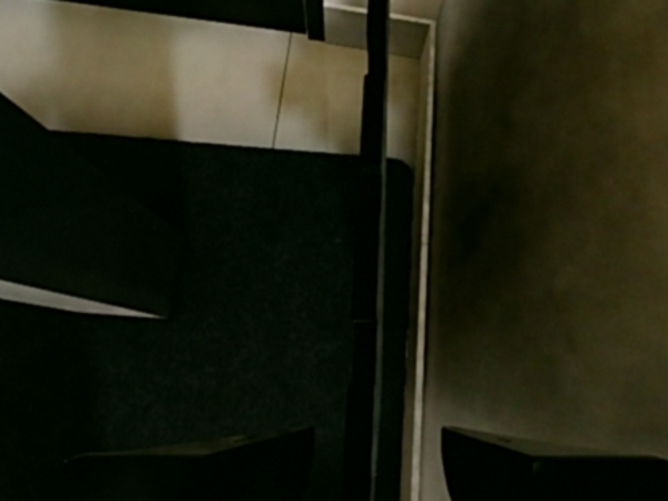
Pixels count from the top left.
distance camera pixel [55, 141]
43 centimetres
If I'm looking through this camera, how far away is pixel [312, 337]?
74 centimetres
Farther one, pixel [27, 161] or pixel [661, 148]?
pixel [27, 161]
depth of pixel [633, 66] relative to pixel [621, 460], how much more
12 centimetres
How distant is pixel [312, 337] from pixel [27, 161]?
47 centimetres
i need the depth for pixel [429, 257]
66 centimetres
